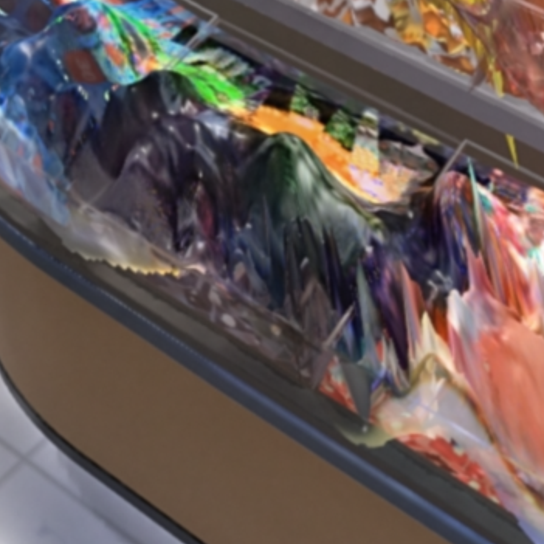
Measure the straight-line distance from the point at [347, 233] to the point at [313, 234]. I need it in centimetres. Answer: 3.2
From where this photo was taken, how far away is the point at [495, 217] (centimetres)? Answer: 57.5
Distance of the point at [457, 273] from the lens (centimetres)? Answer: 58.0
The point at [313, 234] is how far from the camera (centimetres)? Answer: 59.5
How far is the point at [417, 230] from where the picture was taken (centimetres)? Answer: 61.4
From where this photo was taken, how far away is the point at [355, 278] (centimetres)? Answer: 59.3
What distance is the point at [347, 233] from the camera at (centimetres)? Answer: 60.1
